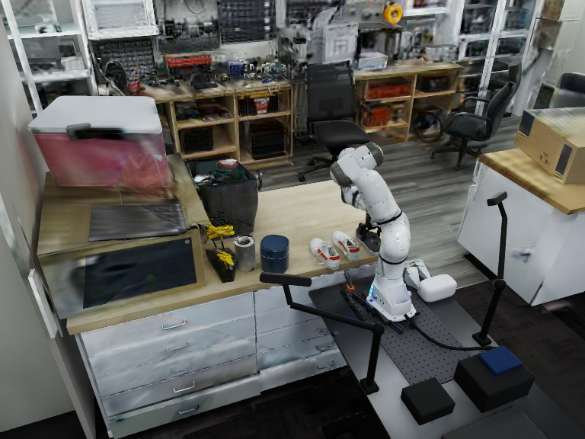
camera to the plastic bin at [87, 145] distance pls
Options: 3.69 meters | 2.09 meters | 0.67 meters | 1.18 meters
2.09 meters
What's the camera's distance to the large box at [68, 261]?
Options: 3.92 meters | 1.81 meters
1.81 meters
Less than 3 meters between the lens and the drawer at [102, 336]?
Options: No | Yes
Yes
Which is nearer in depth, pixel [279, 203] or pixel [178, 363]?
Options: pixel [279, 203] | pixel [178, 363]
pixel [178, 363]
